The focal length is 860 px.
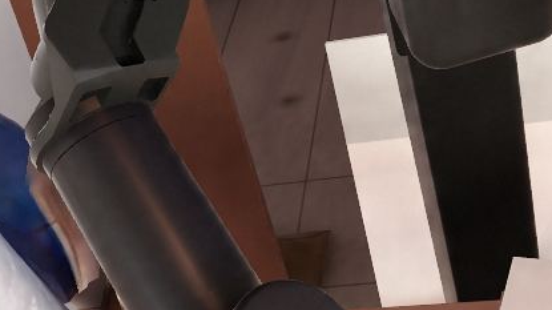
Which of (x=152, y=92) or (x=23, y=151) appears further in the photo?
(x=23, y=151)

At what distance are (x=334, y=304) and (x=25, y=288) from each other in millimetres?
1731

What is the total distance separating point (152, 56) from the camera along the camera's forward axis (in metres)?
0.524

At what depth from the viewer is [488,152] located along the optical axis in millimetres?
1250

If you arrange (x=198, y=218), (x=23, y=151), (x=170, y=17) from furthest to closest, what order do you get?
(x=23, y=151)
(x=170, y=17)
(x=198, y=218)

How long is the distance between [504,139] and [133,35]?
32.73 inches

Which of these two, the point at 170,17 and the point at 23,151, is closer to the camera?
the point at 170,17

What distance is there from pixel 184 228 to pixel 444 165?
80.6 centimetres

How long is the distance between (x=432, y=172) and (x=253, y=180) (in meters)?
0.731

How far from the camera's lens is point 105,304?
252.1 cm

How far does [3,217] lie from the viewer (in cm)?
220.5

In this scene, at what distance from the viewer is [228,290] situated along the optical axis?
497 mm

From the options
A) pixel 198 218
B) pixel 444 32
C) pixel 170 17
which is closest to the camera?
pixel 198 218

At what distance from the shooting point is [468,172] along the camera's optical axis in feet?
4.155

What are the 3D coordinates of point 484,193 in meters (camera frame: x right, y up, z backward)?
(0.318, -0.059, -1.295)

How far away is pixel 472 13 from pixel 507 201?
0.482 m

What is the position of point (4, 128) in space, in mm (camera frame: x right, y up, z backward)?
(-687, 68, -2224)

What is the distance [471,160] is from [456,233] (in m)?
0.141

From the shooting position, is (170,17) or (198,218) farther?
(170,17)

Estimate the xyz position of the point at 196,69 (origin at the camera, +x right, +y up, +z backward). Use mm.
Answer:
(-174, 187, -1896)

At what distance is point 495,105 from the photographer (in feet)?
3.946

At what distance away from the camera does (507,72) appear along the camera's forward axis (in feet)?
3.847

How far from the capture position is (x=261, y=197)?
195.2cm
